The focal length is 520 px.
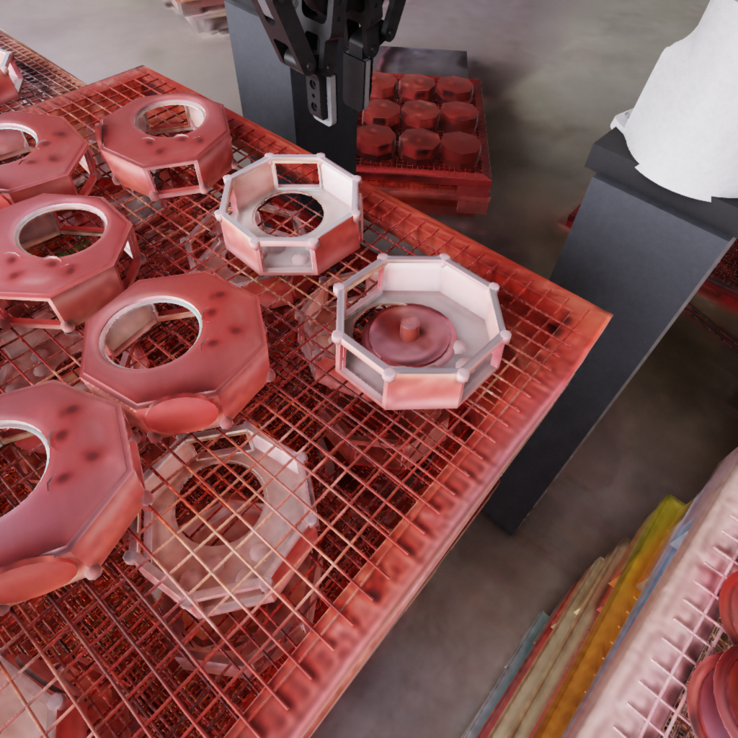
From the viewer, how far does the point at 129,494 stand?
0.289 metres

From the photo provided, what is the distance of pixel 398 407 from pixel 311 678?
0.163m

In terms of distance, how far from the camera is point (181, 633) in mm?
366

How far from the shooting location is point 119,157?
46.7 centimetres

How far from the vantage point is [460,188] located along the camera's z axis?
154.3cm

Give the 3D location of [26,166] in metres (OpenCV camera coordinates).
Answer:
(-0.293, -0.173, 0.447)

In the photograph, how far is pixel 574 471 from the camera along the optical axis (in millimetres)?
1216

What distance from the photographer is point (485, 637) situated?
100.0 centimetres

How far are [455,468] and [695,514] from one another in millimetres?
229

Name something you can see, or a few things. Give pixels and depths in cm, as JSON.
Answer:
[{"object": "red mesh tray", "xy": [570, 321], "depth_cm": 41.5}, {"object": "dark red octagonal blocks", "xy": [457, 120], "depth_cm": 162.5}]

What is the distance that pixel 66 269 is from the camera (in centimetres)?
38.0

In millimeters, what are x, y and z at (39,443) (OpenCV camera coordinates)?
(-245, 55, 389)

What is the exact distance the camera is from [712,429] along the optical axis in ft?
4.249

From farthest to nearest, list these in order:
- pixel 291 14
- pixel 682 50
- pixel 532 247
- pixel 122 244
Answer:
1. pixel 532 247
2. pixel 682 50
3. pixel 122 244
4. pixel 291 14

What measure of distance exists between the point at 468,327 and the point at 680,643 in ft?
0.809

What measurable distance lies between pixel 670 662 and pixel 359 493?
0.219 metres

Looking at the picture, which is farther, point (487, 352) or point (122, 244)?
point (122, 244)

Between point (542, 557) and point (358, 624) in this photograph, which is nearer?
point (358, 624)
